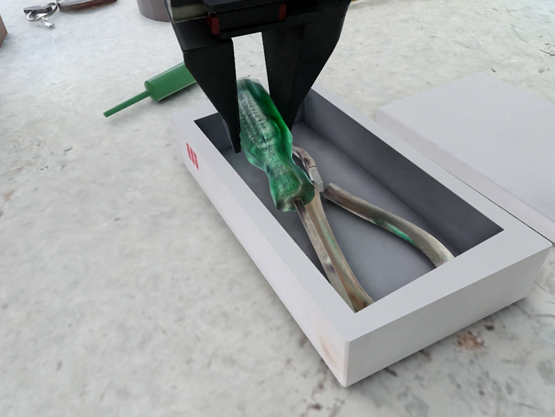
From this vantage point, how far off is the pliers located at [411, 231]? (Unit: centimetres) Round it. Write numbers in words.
twenty-two centimetres

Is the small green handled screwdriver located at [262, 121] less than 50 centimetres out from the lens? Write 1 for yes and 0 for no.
1

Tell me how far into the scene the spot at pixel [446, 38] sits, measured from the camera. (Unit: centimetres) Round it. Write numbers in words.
forty-one centimetres

